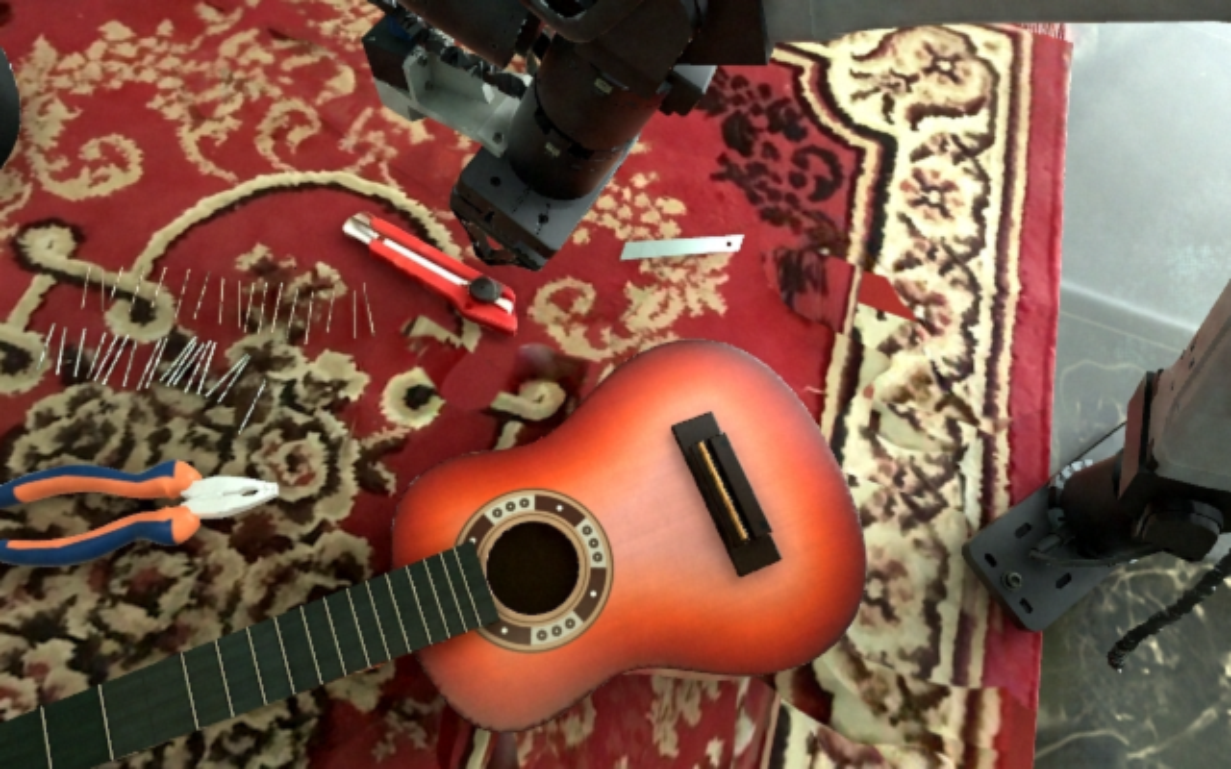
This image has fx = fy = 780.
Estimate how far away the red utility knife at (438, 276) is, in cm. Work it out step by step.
True size ≈ 14.4 cm
Edge pixels: (342, 225), (515, 318)
Apparent size = √((515 - 342)² + (318 - 225)²) = 196 px
Depth = focal length × true size / apparent size = 780 × 14.4 / 196 = 57.3 cm
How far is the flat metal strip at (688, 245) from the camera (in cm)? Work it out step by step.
True size ≈ 9.6 cm
Edge pixels: (623, 251), (742, 241)
Apparent size = √((742 - 623)² + (251 - 241)²) = 119 px
Depth = focal length × true size / apparent size = 780 × 9.6 / 119 = 62.9 cm
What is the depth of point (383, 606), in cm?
39.8
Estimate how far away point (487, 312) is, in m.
0.544
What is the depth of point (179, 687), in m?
0.370
